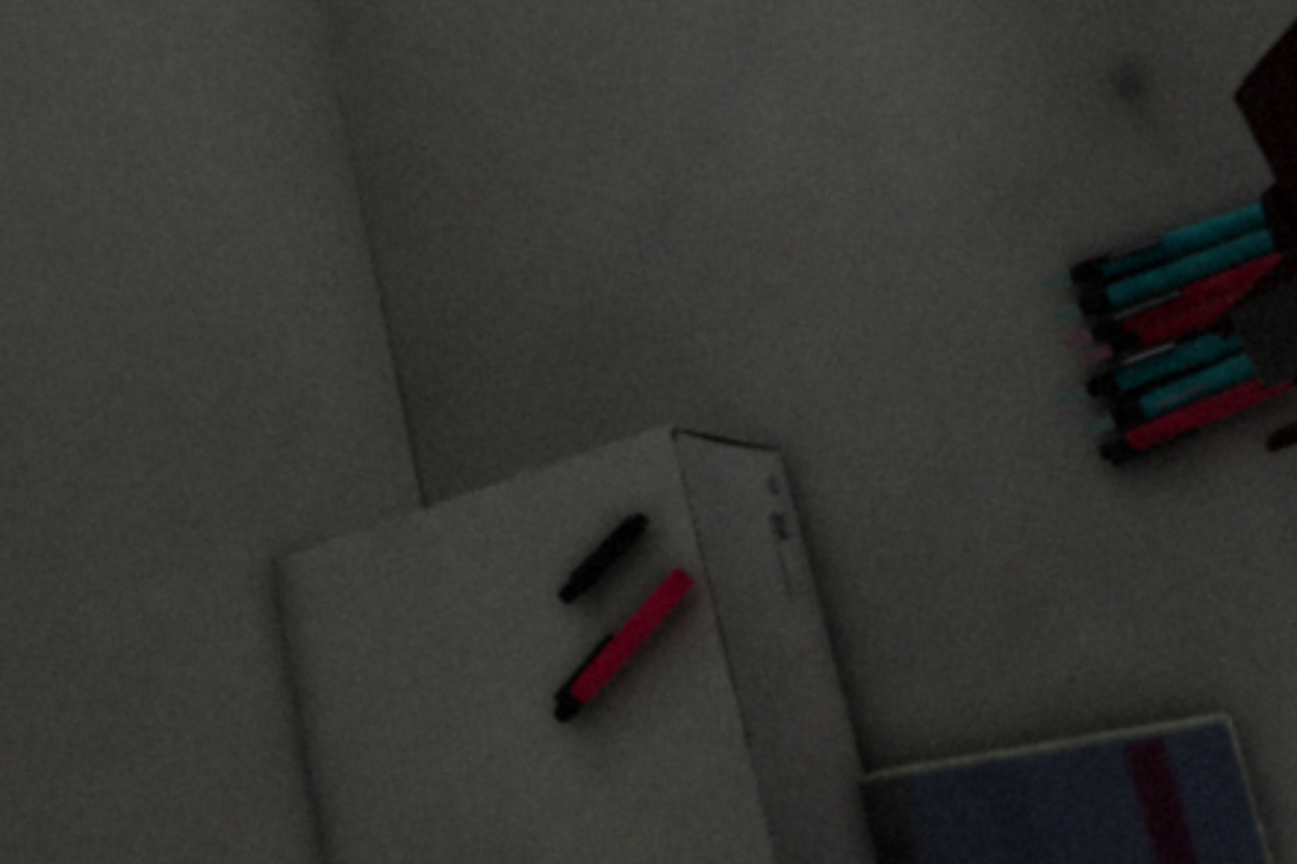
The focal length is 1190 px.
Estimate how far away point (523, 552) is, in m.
0.495
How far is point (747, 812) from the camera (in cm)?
44.6
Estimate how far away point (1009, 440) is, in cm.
53.6
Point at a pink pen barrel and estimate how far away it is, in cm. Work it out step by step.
Location: (593, 679)
Edge pixels: (555, 716), (685, 572)
Size in the image = sqrt((685 - 555)^2 + (716 - 572)^2) = 194 px
Real size ≈ 7.9 cm
Depth = focal length * real size / size in the image = 1190 * 7.9 / 194 = 48.5 cm
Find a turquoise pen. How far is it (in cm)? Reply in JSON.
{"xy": [1098, 263], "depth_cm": 51.1}
